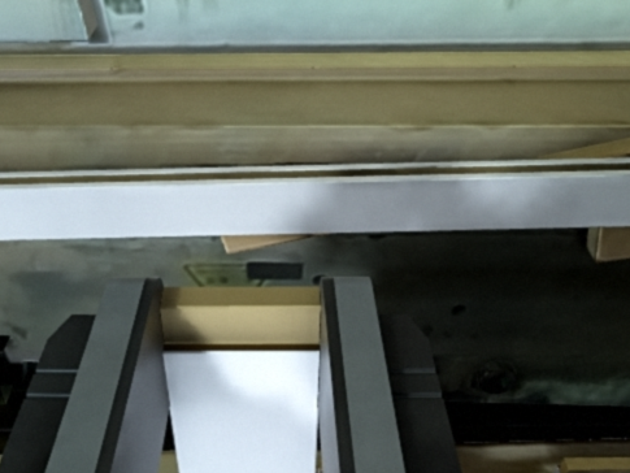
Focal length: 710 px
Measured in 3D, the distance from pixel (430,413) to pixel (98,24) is 311 mm.
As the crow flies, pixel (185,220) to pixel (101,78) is 90 mm.
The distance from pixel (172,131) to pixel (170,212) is 33 mm.
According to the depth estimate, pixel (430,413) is 83 mm from the camera.
